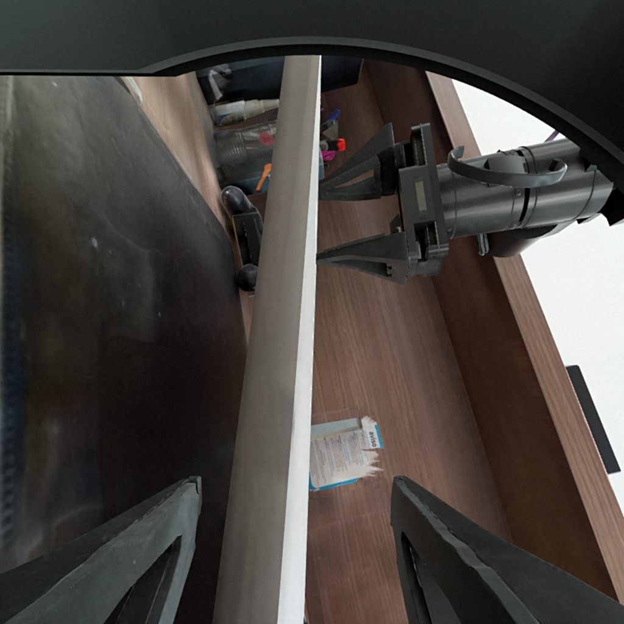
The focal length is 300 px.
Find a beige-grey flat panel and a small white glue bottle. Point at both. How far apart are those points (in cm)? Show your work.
Beige-grey flat panel: at (281, 407), depth ≈ 9.3 cm
Small white glue bottle: at (231, 112), depth ≈ 47.5 cm
Gap in the image plane ≈ 36.2 cm
Depth gap = 47.5 − 9.3 = 38.2 cm
Distance = √(gap in the image plane² + depth gap²) = √(36.2² + 38.2²) = 52.6 cm
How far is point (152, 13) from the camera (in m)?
0.014
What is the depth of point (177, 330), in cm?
19.8
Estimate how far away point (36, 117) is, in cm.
11.6
